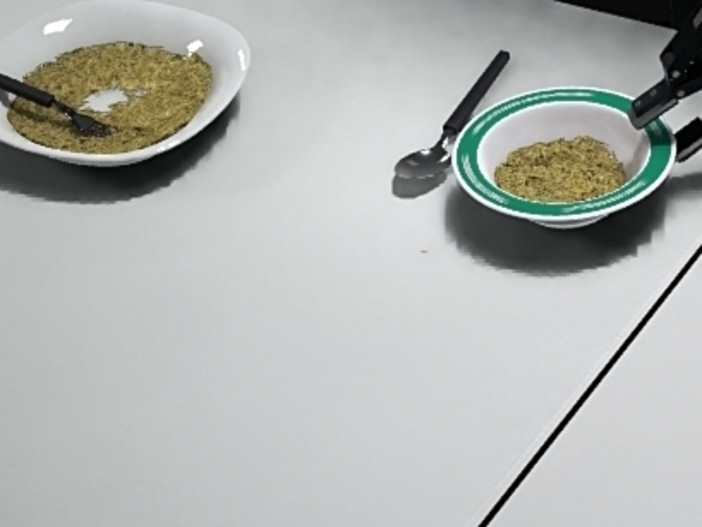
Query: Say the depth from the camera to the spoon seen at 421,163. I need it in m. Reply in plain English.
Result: That's 2.82 metres.
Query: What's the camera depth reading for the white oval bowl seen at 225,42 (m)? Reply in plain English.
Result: It's roughly 2.92 metres from the lens.
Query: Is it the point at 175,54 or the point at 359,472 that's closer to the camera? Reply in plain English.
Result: The point at 359,472, I think.
